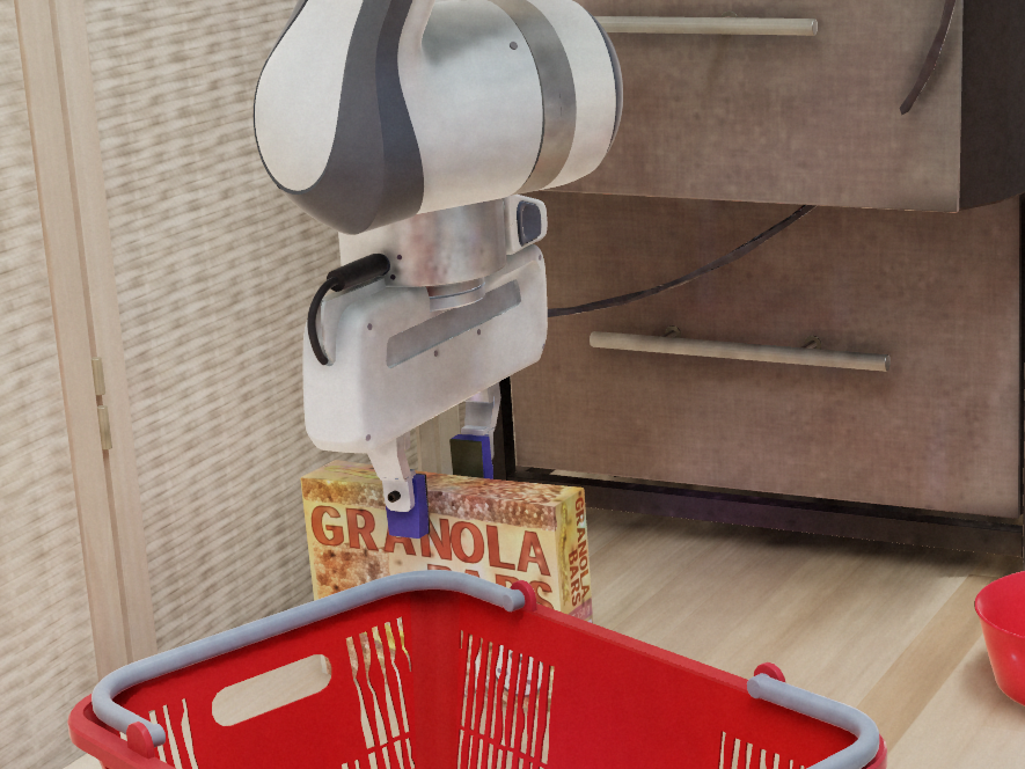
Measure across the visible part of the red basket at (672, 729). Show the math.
Physical size ~ 30.5 cm
Opposite edges: (68, 729), (879, 729)
Apparent size = 879 - 68 = 811 px
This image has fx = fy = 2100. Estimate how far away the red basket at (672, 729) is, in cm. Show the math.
Depth = focal length * physical size / apparent size = 2100 * 30.5 / 811 = 79.0 cm
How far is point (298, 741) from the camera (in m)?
0.89
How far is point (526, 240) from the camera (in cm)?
114.3
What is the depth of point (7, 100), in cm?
109.8
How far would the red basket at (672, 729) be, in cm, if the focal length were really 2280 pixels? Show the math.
Depth = focal length * physical size / apparent size = 2280 * 30.5 / 811 = 85.7 cm
